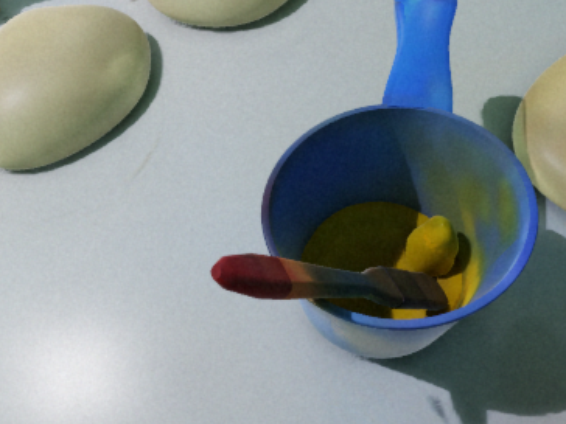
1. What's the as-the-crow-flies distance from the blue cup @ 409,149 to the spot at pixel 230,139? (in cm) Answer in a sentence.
The Euclidean distance from the blue cup @ 409,149 to the spot at pixel 230,139 measures 19.6 cm.
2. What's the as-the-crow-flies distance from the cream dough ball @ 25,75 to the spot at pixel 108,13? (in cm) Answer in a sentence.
The Euclidean distance from the cream dough ball @ 25,75 to the spot at pixel 108,13 measures 11.5 cm.
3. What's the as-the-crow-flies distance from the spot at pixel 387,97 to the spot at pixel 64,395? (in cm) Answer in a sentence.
The Euclidean distance from the spot at pixel 387,97 to the spot at pixel 64,395 measures 32.3 cm.
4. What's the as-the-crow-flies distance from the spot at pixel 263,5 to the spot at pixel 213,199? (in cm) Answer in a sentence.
The Euclidean distance from the spot at pixel 263,5 to the spot at pixel 213,199 measures 23.3 cm.
